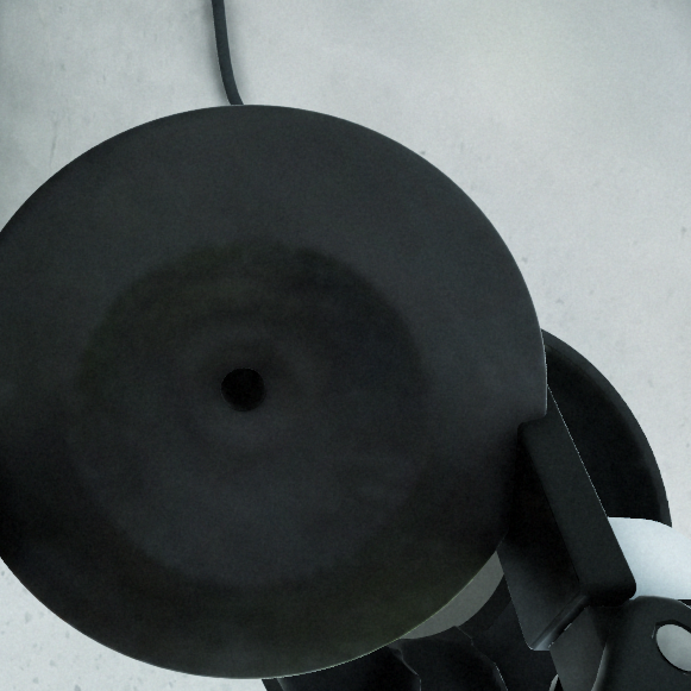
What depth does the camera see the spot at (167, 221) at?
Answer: 9.5 centimeters
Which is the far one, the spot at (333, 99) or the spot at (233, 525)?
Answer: The spot at (333, 99)
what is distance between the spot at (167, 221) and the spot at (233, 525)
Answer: 4.8 centimeters
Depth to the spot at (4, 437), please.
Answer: 10.0 centimeters
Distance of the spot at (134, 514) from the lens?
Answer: 10.9 centimeters
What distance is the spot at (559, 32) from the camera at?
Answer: 44.5 centimeters
